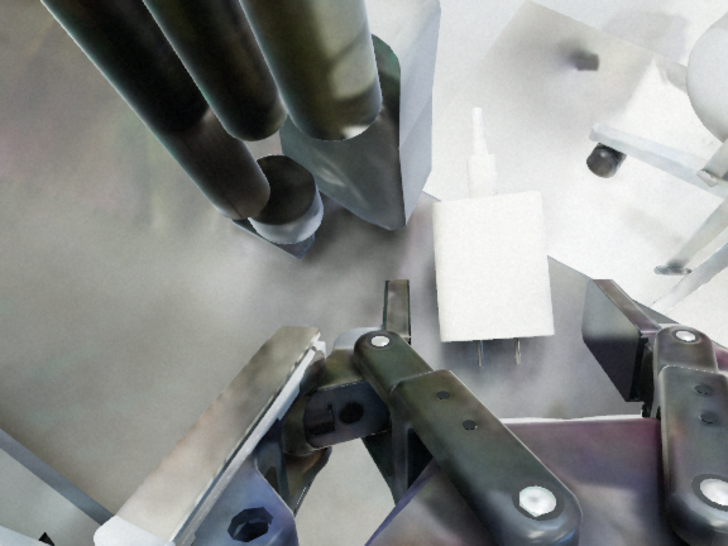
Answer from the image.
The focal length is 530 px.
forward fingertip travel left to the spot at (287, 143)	3.0 cm.
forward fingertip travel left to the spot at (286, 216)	2.4 cm.
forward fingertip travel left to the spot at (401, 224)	1.7 cm.
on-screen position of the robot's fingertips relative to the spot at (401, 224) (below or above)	Below.
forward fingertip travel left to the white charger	0.6 cm.
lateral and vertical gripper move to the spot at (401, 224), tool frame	Left 3.0 cm and up 2.2 cm.
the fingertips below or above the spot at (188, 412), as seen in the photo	Above.
